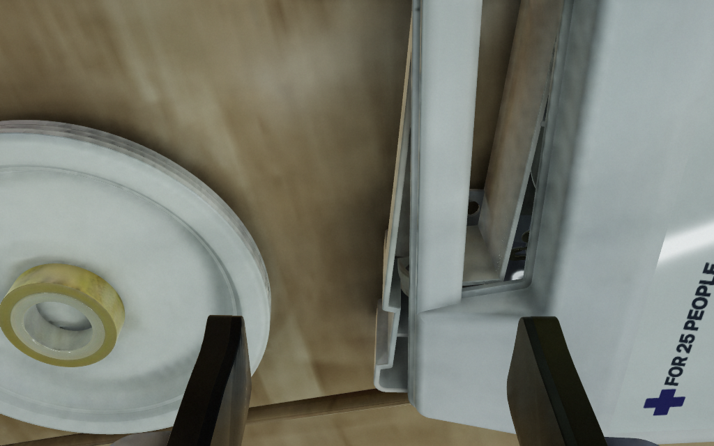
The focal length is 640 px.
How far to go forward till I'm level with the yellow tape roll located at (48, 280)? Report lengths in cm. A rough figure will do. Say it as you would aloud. Nine centimetres
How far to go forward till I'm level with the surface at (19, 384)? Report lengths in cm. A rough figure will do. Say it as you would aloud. Ten centimetres
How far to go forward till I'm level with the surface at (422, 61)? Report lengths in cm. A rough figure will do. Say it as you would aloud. Seven centimetres
